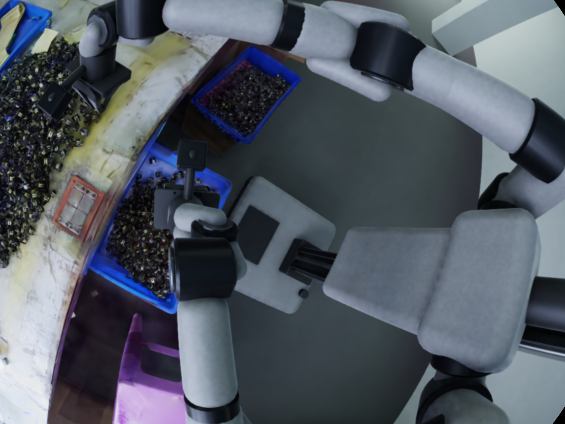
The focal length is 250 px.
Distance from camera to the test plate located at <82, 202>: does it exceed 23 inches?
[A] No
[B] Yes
[A]

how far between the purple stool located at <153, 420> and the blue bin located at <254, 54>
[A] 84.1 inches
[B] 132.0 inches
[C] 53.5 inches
[C]

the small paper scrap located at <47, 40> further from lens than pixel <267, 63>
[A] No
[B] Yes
[A]

